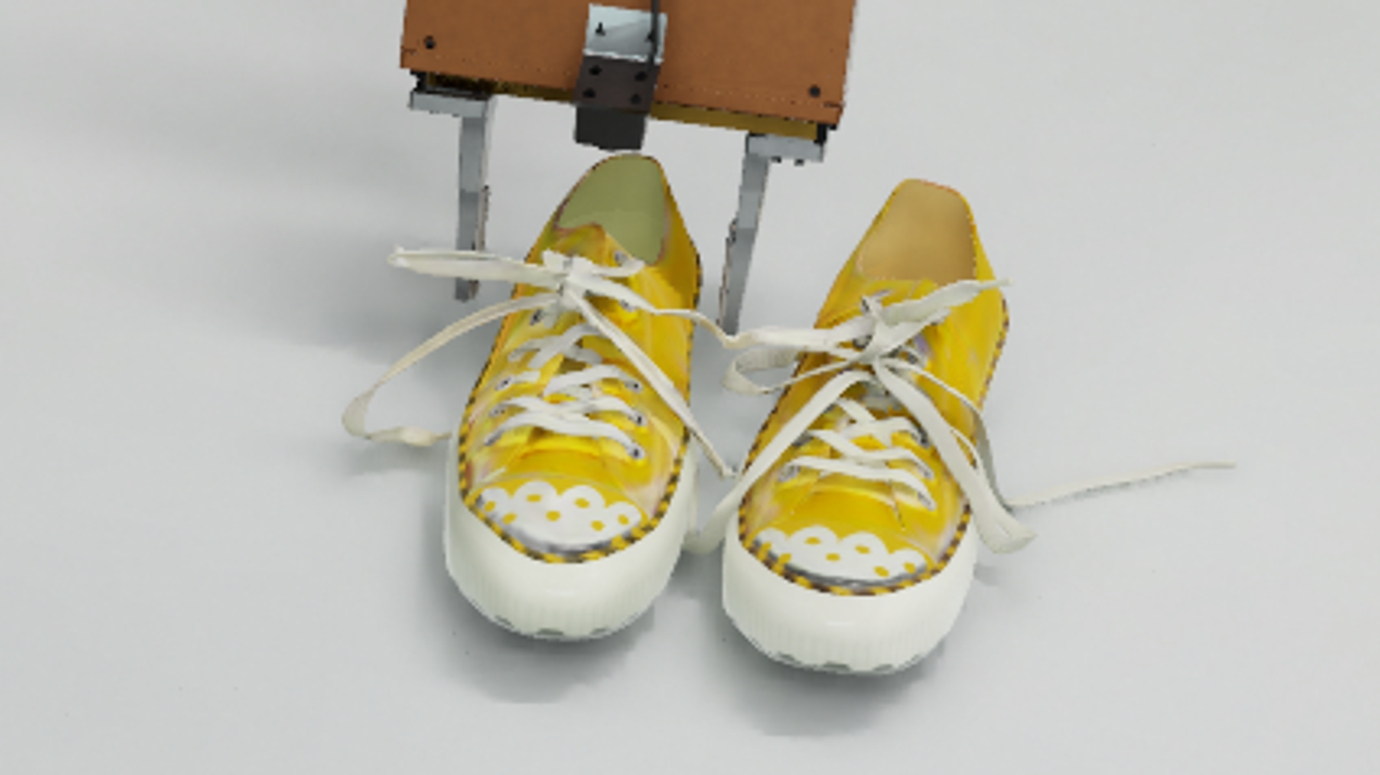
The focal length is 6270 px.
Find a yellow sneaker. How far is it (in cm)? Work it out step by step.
Position in the image: (896, 529)
Endpoints: (770, 465), (942, 638)
Apparent size = √((942 - 770)² + (638 - 465)²) = 244 px
True size ≈ 8.6 cm
Depth = focal length · true size / apparent size = 6270 · 8.6 / 244 = 221.0 cm
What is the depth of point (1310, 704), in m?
2.111
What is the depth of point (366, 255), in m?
2.296
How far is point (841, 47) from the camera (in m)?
2.182
